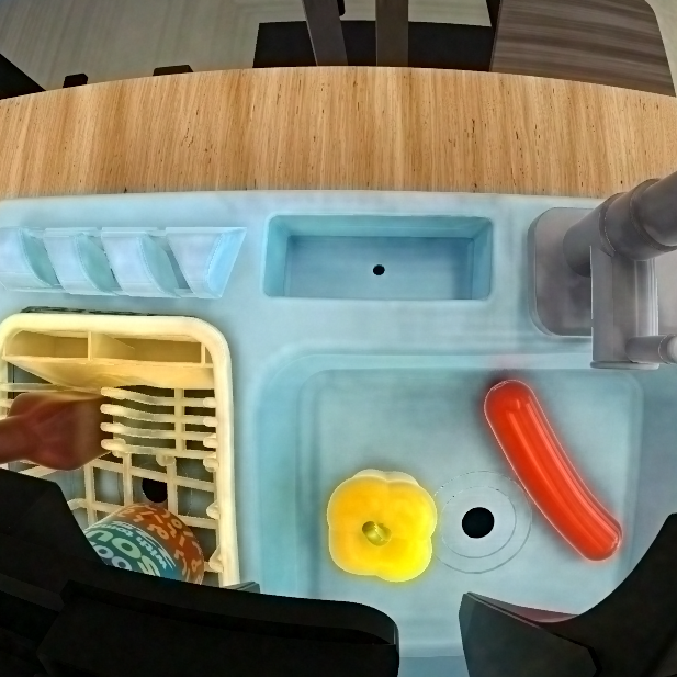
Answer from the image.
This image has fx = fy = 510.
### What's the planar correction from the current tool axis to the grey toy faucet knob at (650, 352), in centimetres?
Right: 8.3 centimetres, up: 7.8 centimetres.

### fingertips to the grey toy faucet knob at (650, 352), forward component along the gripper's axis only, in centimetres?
1.4 centimetres.

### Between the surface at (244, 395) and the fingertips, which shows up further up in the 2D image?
The surface at (244, 395).

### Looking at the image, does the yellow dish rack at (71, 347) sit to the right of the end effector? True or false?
False.

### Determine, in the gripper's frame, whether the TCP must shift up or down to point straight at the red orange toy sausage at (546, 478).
Down.

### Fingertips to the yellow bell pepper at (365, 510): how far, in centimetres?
5.4 centimetres.

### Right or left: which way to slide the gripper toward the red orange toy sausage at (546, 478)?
Right.

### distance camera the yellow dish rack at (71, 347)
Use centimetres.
23.8 centimetres.

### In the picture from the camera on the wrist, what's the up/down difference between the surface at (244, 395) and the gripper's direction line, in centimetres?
Up: 3.5 centimetres.

